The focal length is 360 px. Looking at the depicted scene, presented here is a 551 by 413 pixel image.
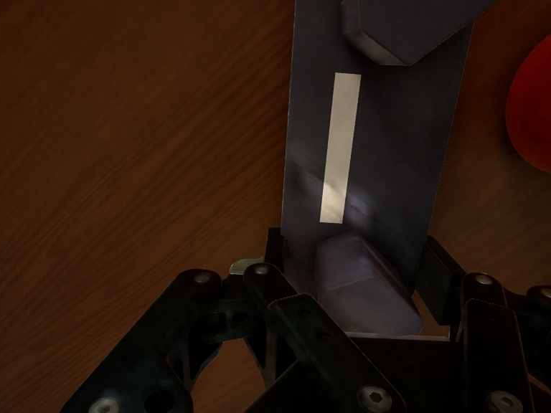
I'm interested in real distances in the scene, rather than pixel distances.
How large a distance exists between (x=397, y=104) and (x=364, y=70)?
1.7 centimetres

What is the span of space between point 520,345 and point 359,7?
90 mm

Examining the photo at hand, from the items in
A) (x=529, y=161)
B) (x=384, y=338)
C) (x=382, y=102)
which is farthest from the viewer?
(x=529, y=161)

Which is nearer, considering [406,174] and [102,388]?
[102,388]

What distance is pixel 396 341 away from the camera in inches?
3.58

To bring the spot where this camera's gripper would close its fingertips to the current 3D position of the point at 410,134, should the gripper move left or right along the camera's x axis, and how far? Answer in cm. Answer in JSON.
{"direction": "right", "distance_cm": 1.8}

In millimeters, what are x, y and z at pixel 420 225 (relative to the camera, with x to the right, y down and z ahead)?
(60, 8, 147)

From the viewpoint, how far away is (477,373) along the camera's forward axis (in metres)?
0.07

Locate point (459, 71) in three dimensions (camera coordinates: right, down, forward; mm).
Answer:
(65, -48, 126)

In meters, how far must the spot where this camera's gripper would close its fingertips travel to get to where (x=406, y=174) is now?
0.04

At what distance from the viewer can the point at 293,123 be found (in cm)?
13.4

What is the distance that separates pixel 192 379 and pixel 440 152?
11.5 centimetres

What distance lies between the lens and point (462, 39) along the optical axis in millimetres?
122

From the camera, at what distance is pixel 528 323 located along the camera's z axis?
0.11 m

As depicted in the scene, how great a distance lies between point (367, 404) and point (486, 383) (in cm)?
2.7

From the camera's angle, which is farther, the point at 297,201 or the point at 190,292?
the point at 297,201

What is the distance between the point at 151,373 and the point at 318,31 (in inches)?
4.43

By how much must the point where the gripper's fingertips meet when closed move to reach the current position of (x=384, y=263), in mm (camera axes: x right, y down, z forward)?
(11, 5, -25)

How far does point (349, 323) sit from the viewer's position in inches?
4.84

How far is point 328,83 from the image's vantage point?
129mm

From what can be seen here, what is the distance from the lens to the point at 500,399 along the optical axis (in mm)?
67

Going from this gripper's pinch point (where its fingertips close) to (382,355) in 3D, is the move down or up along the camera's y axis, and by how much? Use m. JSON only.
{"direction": "down", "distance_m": 0.018}

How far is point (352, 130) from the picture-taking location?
0.13 metres

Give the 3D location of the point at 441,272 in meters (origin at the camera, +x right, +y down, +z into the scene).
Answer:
(0.062, 0.025, 0.132)

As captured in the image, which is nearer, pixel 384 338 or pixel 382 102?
pixel 384 338

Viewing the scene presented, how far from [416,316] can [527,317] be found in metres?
0.03

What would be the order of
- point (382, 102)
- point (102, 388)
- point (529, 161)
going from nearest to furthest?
point (102, 388) → point (382, 102) → point (529, 161)
